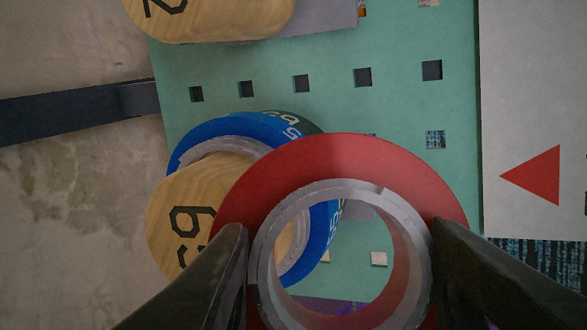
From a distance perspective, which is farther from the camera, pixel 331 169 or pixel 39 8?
pixel 39 8

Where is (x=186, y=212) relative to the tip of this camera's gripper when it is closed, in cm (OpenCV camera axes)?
(-4.9, -0.1, 6.0)

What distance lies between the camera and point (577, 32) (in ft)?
0.529

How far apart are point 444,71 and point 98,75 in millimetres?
195

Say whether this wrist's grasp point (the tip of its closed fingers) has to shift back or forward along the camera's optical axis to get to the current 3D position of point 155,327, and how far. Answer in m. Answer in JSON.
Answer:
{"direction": "back", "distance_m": 0.046}

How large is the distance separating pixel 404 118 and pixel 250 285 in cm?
12.1

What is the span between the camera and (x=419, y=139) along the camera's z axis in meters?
0.197

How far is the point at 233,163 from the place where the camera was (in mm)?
166

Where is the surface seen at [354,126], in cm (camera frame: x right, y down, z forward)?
(2.8, -1.8, 20.7)

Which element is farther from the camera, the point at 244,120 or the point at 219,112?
the point at 219,112

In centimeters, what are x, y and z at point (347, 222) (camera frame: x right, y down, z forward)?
(2.7, 2.9, 22.2)

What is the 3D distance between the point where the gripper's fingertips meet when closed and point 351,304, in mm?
337

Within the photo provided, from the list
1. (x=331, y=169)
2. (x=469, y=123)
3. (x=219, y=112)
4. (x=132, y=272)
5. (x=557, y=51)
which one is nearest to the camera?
(x=331, y=169)

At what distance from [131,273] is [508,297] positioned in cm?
26.4

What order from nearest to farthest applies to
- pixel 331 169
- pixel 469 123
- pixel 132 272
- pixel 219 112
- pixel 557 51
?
pixel 331 169 < pixel 557 51 < pixel 469 123 < pixel 219 112 < pixel 132 272

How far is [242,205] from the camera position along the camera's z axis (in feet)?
0.345

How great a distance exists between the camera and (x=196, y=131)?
189mm

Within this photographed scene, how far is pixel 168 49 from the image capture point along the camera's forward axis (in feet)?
0.768

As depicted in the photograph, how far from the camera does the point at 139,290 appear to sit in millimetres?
292

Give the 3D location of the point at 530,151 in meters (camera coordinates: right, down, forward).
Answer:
(0.095, -0.005, 0.178)

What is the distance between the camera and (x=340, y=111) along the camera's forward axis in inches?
8.17

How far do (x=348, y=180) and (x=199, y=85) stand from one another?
0.502 feet

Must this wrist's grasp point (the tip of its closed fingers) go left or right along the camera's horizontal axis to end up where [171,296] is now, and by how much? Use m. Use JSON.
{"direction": "left", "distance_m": 0.027}

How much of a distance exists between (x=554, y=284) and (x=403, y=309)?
0.041 metres

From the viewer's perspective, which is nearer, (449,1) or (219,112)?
(449,1)

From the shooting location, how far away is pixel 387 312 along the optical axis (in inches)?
4.25

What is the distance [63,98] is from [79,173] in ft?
0.150
